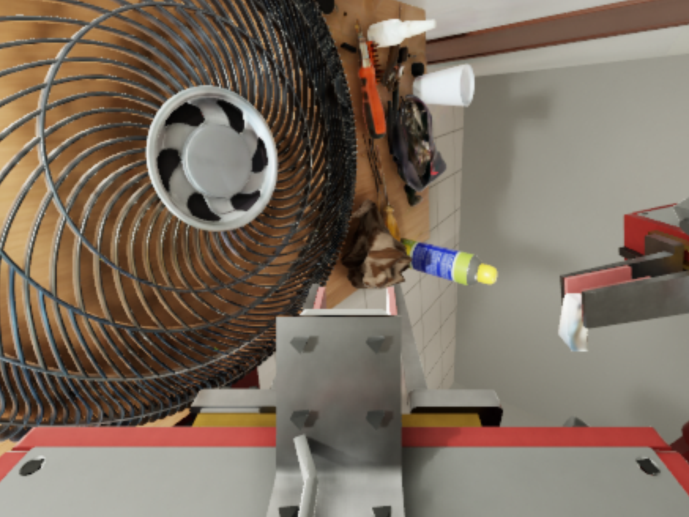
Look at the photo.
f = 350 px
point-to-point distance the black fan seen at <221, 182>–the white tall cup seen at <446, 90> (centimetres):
55.3
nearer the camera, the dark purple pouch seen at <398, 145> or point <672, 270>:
point <672, 270>
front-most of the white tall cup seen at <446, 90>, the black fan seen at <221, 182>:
black fan
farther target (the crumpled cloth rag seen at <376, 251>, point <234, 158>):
crumpled cloth rag seen at <376, 251>
